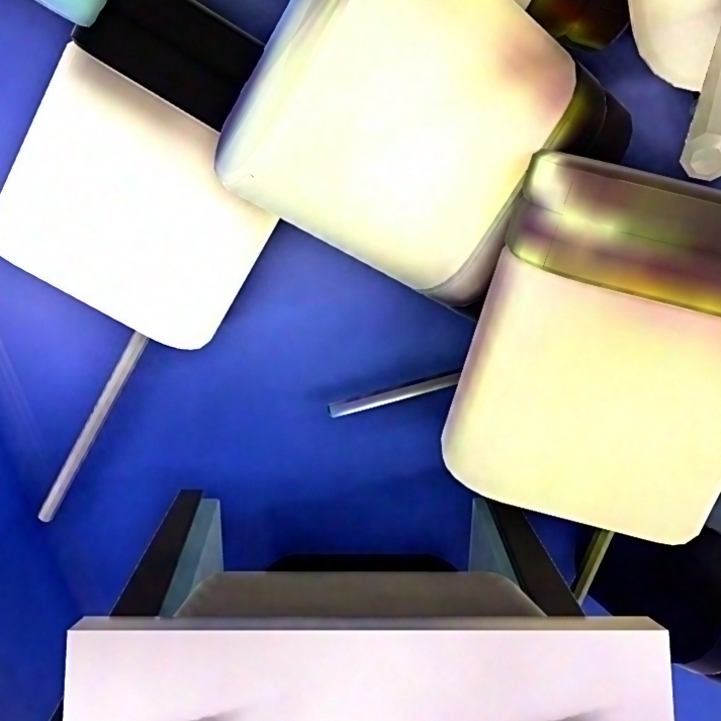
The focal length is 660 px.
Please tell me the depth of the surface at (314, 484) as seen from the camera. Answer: 13.2 centimetres
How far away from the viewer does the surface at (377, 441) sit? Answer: 12.9 centimetres
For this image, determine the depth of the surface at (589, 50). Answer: 9.9 centimetres
